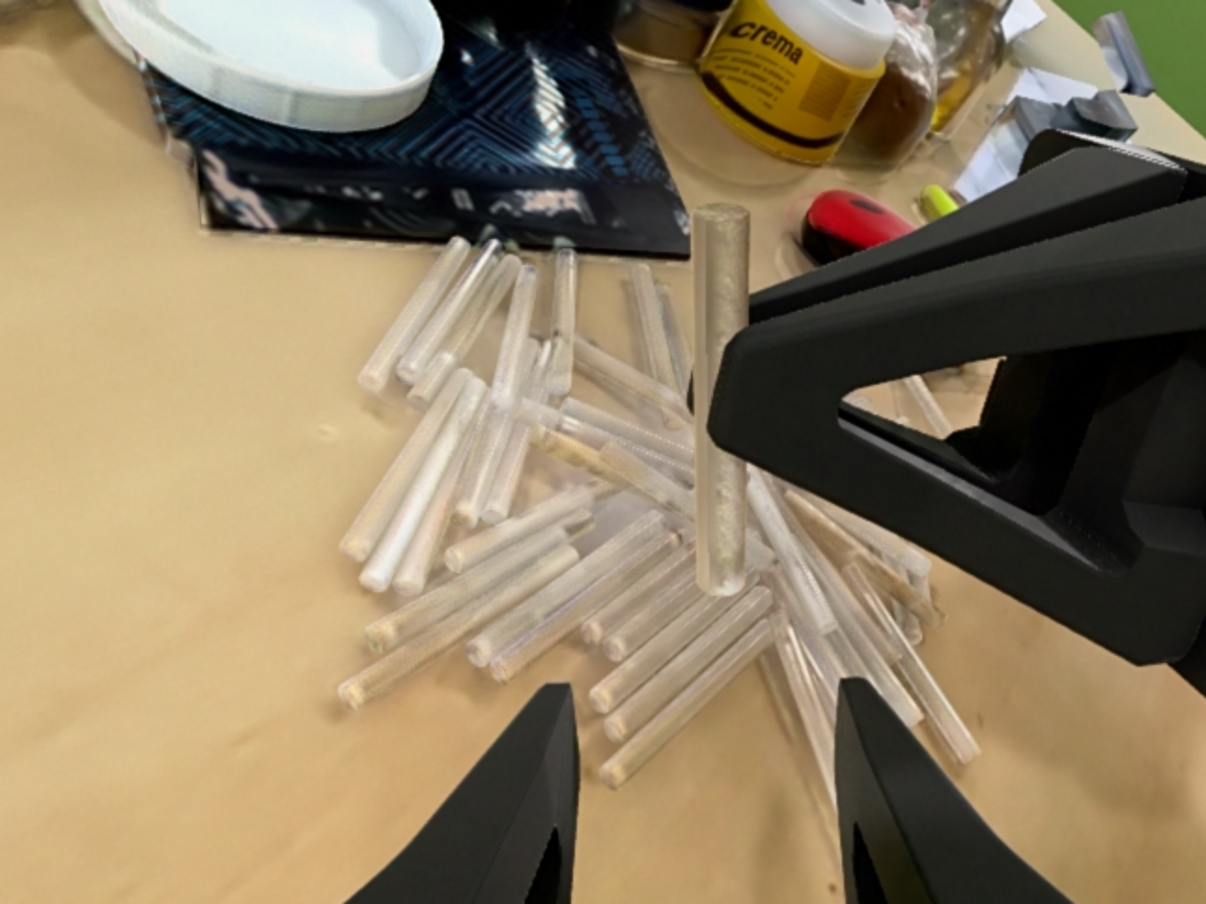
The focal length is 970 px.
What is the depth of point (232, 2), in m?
0.308
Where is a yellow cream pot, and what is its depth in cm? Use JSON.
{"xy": [758, 45], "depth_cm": 44.1}
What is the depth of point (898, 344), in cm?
11.8
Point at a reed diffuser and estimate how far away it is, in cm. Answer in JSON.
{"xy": [975, 47], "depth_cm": 54.6}
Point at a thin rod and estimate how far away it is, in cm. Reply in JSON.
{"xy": [719, 510], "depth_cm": 12.7}
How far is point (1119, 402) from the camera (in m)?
0.137
